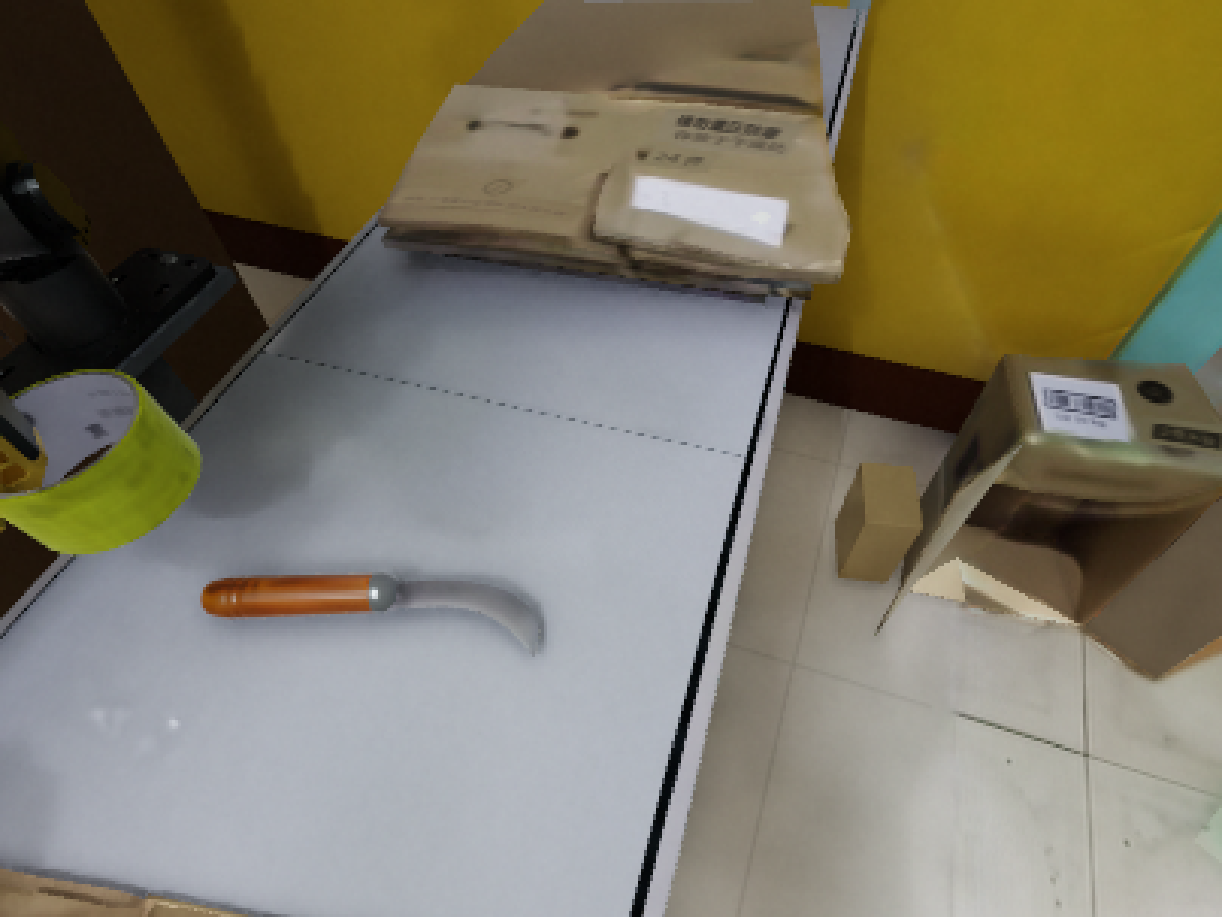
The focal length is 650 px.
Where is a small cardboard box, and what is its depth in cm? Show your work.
Location: (872, 552)
Endpoints: (878, 463), (878, 581)
Apparent span = 581 - 463 = 118 px
Physical span ≈ 23.3 cm
Distance from the camera = focal length * physical span / apparent span = 650 * 23.3 / 118 = 128.3 cm
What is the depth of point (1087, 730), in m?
1.13
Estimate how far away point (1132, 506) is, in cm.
111.5
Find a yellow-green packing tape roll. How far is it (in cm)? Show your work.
Location: (107, 494)
Endpoints: (30, 535), (144, 388)
Apparent span = sqrt((144 - 30)^2 + (535 - 388)^2) = 186 px
Physical span ≈ 8.6 cm
Distance from the camera = focal length * physical span / apparent span = 650 * 8.6 / 186 = 30.1 cm
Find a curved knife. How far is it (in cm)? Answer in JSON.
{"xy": [373, 585], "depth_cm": 36.0}
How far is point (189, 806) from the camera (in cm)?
31.7
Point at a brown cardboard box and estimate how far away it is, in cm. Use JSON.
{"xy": [1093, 506], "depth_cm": 122.2}
